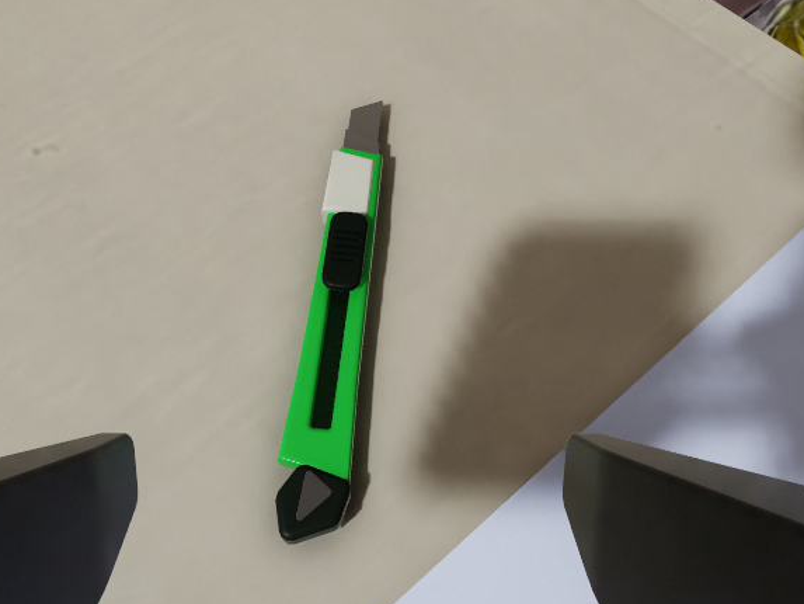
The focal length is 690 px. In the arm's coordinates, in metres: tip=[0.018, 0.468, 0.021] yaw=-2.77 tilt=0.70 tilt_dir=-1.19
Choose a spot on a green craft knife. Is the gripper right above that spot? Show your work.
Green craft knife: pixel (358, 188)
Spot straight below the gripper: (356, 575)
Gap right in the image: about 0.000 m
Gap up in the image: about 0.119 m
Image right, in the arm's axes = (cos(yaw), sin(yaw)) = (cos(-2.77), sin(-2.77)) = (-0.932, -0.363)
Image up, in the arm's axes = (-sin(yaw), cos(yaw)) = (0.363, -0.932)
Move = gap right * image right + gap up * image up = 0.000 * (-0.932, -0.363) + 0.119 * (0.363, -0.932) = (0.043, -0.111) m
Goal = tip + move = (0.018, 0.468) + (0.043, -0.111) = (0.061, 0.357) m
Distance to move = sqrt(0.043^2 + (-0.111)^2) = 0.119 m
Lined up (within 0.02 m)? 0.119 >= 0.02, so no
